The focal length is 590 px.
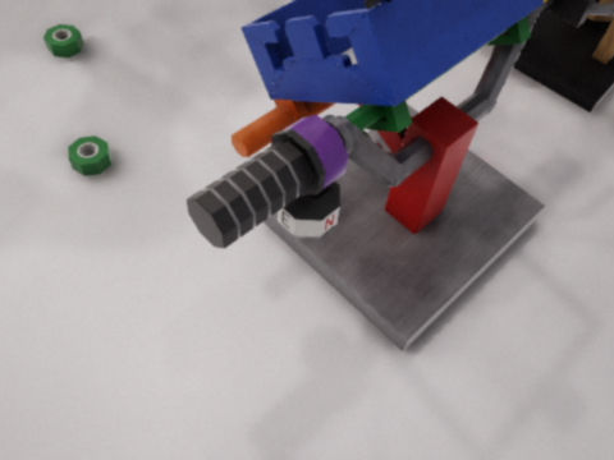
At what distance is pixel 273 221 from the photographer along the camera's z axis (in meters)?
0.395

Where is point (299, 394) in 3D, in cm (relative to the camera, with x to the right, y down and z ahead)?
(-0.4, 9.5, 34.5)

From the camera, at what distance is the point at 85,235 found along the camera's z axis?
39.7 cm

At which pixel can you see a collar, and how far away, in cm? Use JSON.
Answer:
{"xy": [59, 41], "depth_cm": 48.1}

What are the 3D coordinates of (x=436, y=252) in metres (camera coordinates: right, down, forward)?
(0.084, 0.015, 0.382)

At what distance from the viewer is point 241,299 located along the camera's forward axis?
1.235 ft

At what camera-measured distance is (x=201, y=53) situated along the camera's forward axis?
502 millimetres

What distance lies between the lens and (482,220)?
0.399 m

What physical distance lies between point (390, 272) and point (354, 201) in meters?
0.059

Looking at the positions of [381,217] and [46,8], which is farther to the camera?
[46,8]

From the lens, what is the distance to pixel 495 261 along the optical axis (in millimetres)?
403

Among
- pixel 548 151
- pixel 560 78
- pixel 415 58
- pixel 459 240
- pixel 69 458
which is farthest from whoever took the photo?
pixel 560 78

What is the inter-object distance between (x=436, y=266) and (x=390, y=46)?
0.552 feet

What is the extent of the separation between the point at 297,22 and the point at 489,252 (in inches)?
7.80

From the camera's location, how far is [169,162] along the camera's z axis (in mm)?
435

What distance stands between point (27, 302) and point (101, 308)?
4.4cm

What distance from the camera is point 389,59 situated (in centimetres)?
25.1

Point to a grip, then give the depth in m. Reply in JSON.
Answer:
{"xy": [291, 178], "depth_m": 0.244}

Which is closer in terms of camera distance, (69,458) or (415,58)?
(415,58)
